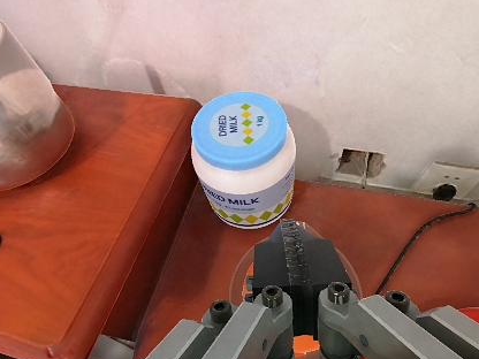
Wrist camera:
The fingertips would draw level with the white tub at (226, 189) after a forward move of 20.0cm.
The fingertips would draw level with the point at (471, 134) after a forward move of 30.0cm.
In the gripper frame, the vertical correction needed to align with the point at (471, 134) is 1.5cm up.
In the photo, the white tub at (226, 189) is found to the left of the gripper.
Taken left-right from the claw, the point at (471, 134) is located 29.4cm to the right.
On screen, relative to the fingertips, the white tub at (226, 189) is higher.
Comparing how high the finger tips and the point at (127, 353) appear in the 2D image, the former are higher.
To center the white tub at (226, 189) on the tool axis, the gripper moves 5.6cm to the left and 4.1cm down.
